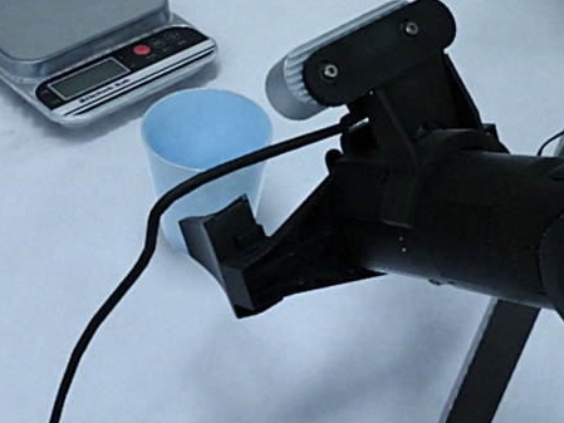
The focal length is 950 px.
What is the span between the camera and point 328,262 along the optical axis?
16.52 inches

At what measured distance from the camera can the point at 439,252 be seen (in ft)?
1.196

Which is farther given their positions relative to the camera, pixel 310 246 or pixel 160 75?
pixel 160 75

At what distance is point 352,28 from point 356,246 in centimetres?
9.5

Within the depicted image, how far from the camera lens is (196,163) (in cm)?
59.7

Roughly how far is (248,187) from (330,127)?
17.1 cm

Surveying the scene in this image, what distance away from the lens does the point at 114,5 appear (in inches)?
27.87

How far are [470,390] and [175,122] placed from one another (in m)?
0.976

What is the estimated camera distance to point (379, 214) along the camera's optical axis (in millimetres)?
384

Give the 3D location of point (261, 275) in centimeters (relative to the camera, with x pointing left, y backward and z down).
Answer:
(0.8, -39.6, 2.7)

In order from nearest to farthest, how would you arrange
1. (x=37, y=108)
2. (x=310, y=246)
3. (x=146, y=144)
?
(x=310, y=246) → (x=146, y=144) → (x=37, y=108)

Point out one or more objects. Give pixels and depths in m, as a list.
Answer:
- silver electronic scale (124, 49): 0.693 m

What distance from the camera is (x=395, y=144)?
1.225ft

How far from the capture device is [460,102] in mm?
391

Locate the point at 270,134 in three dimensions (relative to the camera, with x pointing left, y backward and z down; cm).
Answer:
(0.6, -53.8, -4.4)

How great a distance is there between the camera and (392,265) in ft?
1.309

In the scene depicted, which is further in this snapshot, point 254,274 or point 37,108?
point 37,108

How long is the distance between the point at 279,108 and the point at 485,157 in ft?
0.270
